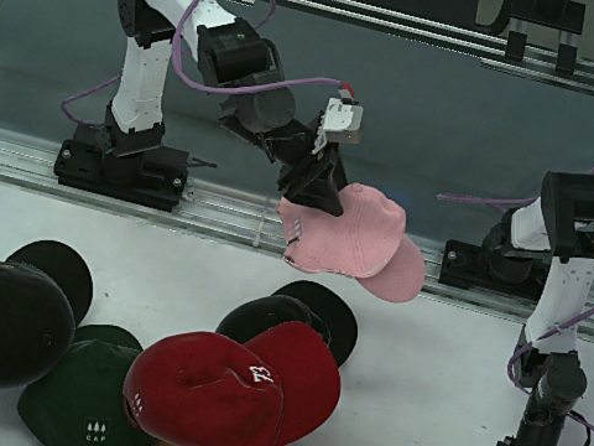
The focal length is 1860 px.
Input: depth of the spot at (251,281)
A. 9.1 ft B. 5.1 ft
Output: A
Input: Please compute the straight-line distance between the pink hat seen at (332,239) and the red hat seen at (280,400).
A. 0.5 ft B. 1.2 ft C. 0.7 ft
Output: C
Input: how far is the spot at (328,340) from the spot at (114,423) in real life
A. 0.2 ft B. 0.5 ft C. 0.1 ft D. 1.1 ft
Output: D
Input: From where the camera is, is the pink hat seen at (332,239) the more distant one compared to the spot at (246,250)?
A. Yes B. No
Output: B
Input: Distance of the red hat seen at (280,400) from the lens?
A. 16.1 ft B. 1.8 ft C. 7.8 ft D. 3.8 ft
Output: C
